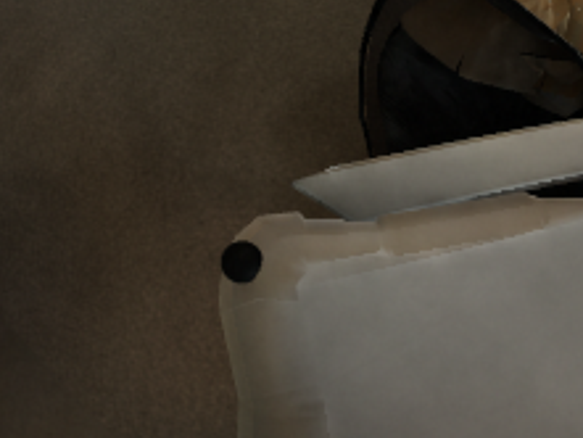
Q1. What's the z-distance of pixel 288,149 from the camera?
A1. 105.7 centimeters

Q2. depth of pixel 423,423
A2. 8.1 centimeters

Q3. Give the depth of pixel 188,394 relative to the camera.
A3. 97.4 centimeters

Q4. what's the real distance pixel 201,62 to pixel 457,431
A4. 109.6 centimeters

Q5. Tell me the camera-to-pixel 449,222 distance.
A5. 8.9 centimeters

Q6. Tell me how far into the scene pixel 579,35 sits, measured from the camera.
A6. 48.4 centimeters

